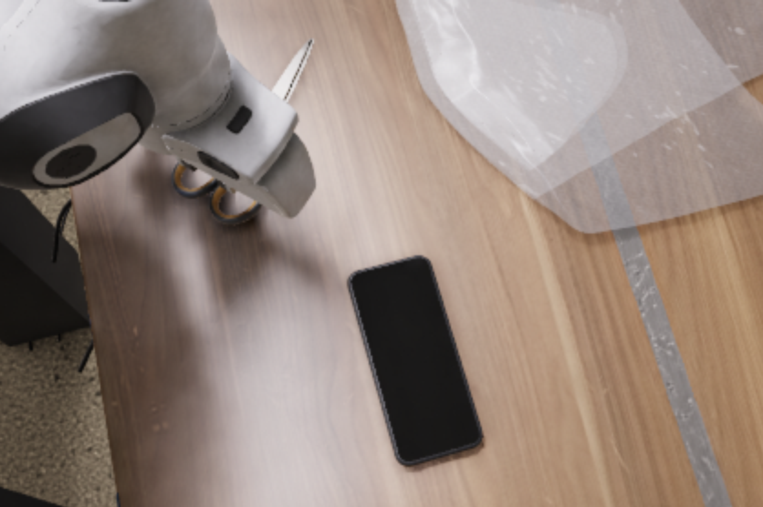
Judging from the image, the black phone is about 7 inches long.
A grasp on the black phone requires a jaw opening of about 3 inches.
